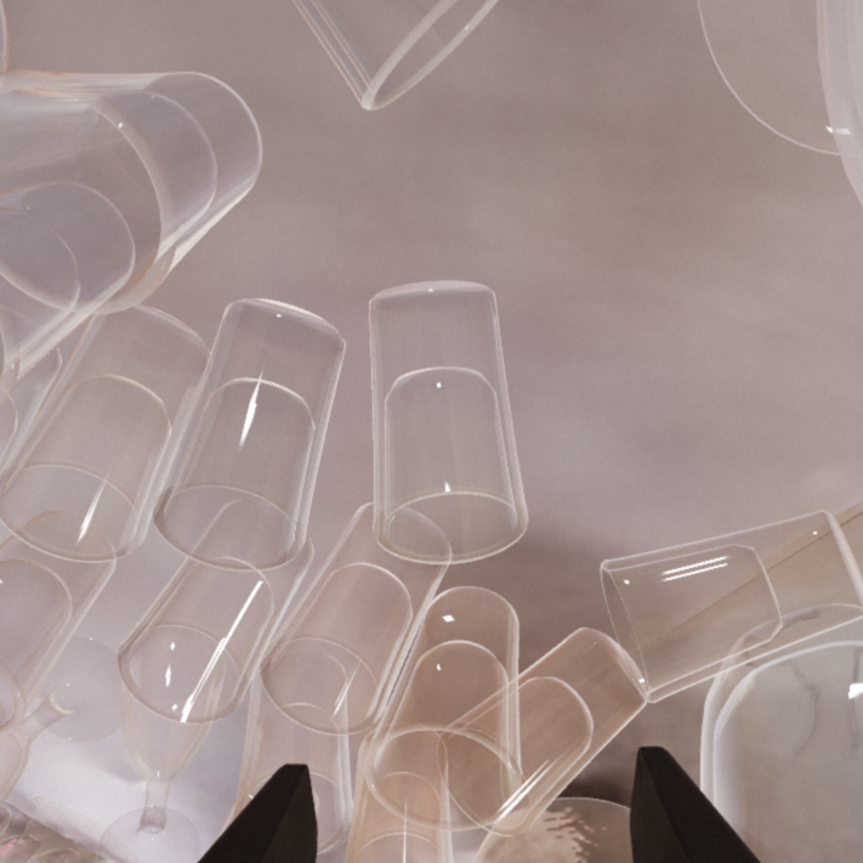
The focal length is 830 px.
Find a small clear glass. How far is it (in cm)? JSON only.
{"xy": [425, 433], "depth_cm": 15.8}
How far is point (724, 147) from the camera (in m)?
0.15
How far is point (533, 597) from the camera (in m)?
0.21
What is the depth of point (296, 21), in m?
0.15
